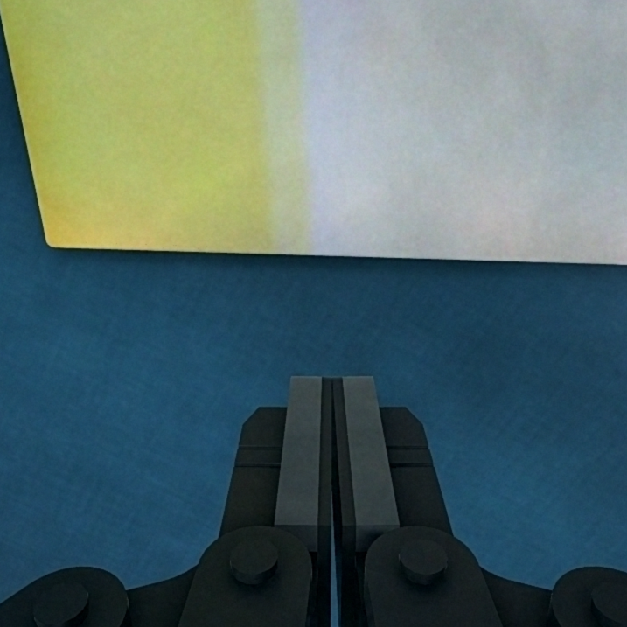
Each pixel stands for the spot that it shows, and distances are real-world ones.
The spot at pixel column 607, row 257 and the spot at pixel column 101, row 72 are one hundred two millimetres apart.
The Euclidean distance from the spot at pixel column 601, row 91 to the spot at pixel column 92, row 73 measures ninety-two millimetres.
The camera sees the spot at pixel column 59, row 247 at a depth of one hundred thirty-eight millimetres.
A straight line from the spot at pixel column 502, row 365 to the spot at pixel column 59, row 247 would be ninety-seven millimetres long.
Along the optical axis, the spot at pixel column 502, row 365 lies beyond the spot at pixel column 92, row 73 by twenty-one millimetres.
The range from the camera to the spot at pixel column 13, row 524 is one hundred seventy-seven millimetres.
